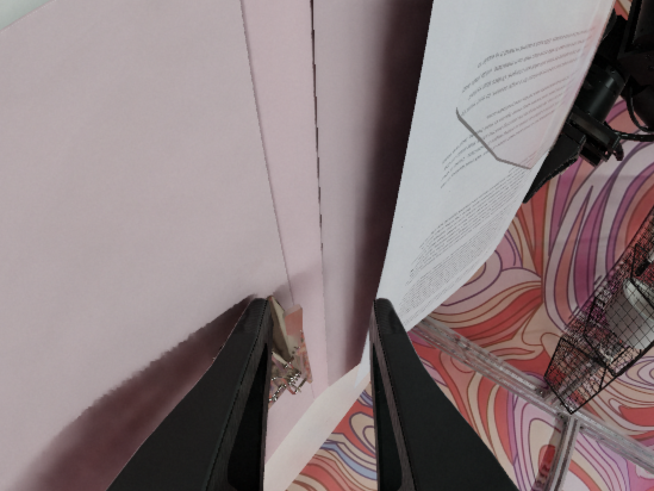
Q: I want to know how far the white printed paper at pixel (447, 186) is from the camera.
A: Approximately 161 millimetres.
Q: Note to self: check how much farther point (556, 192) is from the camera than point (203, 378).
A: Approximately 432 millimetres.
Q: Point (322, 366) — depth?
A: Approximately 244 millimetres.
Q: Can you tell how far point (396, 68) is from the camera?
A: Approximately 96 millimetres.
